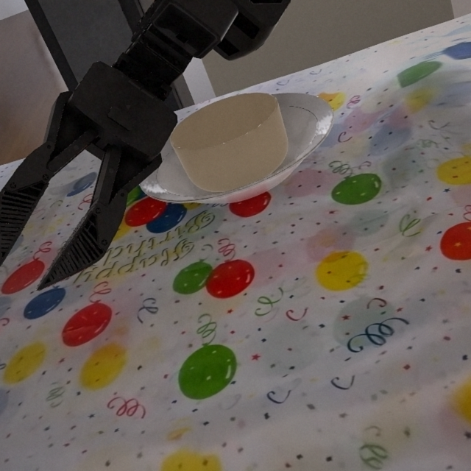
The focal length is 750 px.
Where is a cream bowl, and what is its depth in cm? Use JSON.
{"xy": [251, 139], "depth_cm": 66.6}
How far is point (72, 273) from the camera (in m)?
0.55
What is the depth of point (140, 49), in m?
0.58
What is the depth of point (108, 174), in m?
0.58
